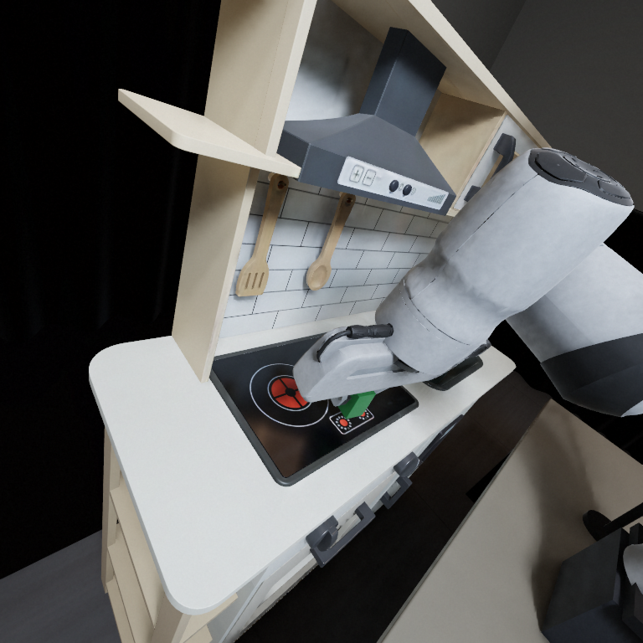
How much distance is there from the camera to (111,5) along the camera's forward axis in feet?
2.32

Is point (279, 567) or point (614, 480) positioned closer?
point (279, 567)

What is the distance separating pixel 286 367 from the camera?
0.46 meters

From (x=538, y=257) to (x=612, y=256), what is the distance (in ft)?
0.33

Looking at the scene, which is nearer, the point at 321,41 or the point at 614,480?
the point at 321,41

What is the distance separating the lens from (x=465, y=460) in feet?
4.10

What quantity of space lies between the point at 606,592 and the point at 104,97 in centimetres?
127.3

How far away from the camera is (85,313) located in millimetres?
1044

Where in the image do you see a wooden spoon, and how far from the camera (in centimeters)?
[321, 269], 48.2 centimeters

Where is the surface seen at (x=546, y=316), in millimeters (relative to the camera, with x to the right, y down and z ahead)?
(177, -4, 254)

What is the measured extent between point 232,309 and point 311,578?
27.28 inches

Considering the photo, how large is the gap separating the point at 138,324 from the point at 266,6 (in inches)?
47.15

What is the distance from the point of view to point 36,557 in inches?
24.07

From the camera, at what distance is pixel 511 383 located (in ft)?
6.32

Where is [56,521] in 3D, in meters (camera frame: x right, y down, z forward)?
(-0.546, 0.412, 0.664)

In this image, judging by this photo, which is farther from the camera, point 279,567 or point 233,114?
point 279,567

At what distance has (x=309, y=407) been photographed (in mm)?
410

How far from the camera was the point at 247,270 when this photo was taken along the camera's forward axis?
0.39 meters

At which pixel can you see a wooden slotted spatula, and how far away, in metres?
(254, 285), 0.412 metres
